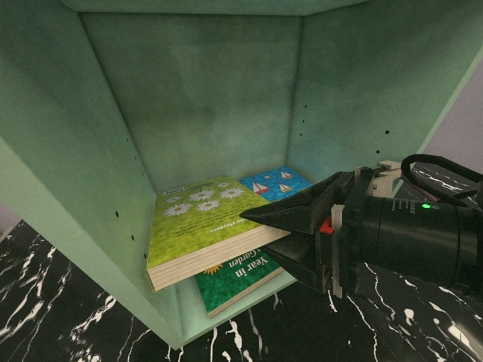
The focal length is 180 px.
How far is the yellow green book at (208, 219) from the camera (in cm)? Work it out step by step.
Real size ≈ 13.0 cm
Opposite edges: (149, 245), (261, 197)
Size in the image = sqrt((261 - 149)^2 + (245 - 197)^2) = 122 px
Distance = focal length * real size / size in the image = 180 * 13.0 / 122 = 19.2 cm
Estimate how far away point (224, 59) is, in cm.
28.2
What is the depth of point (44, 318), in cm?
25.3
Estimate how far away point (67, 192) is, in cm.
8.4
